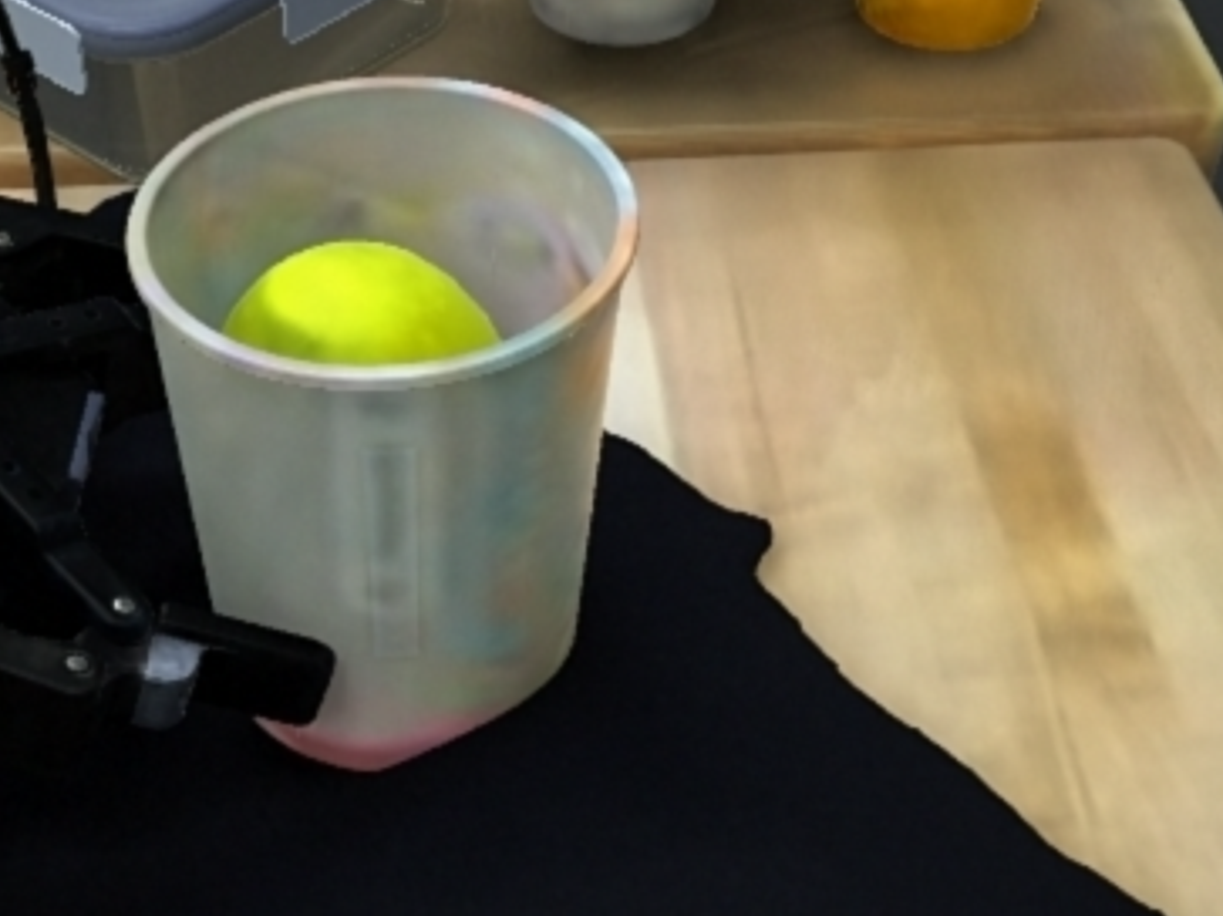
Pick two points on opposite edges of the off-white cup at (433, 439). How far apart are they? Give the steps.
Real size ≈ 13.6 cm
Endpoints: (345, 81), (501, 713)
Size in the image = √((501 - 345)² + (713 - 81)²) = 651 px
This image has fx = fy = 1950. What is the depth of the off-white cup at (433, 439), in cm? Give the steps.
Depth = focal length × real size / size in the image = 1950 × 13.6 / 651 = 40.7 cm
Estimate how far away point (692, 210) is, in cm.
59.3
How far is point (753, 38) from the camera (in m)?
0.658
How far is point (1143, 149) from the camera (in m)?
0.604
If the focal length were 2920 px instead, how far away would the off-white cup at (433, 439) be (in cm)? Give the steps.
Depth = focal length × real size / size in the image = 2920 × 13.6 / 651 = 61.0 cm
